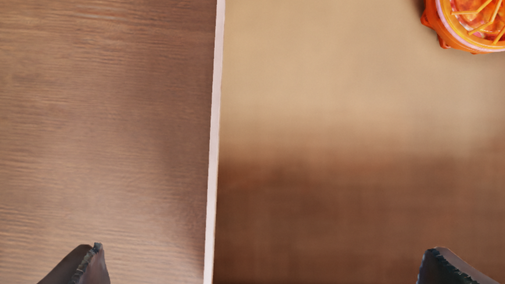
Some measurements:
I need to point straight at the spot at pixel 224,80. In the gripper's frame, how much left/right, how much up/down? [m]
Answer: left: 0.007m, down: 0.025m
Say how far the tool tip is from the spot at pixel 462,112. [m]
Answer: 0.178m
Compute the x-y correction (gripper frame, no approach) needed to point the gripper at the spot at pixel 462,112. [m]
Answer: right: 0.112m, down: 0.039m
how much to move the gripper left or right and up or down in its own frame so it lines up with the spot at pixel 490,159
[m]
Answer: right: 0.126m, down: 0.059m
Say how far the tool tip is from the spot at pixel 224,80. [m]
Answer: 0.142m
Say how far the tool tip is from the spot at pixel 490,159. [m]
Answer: 0.184m
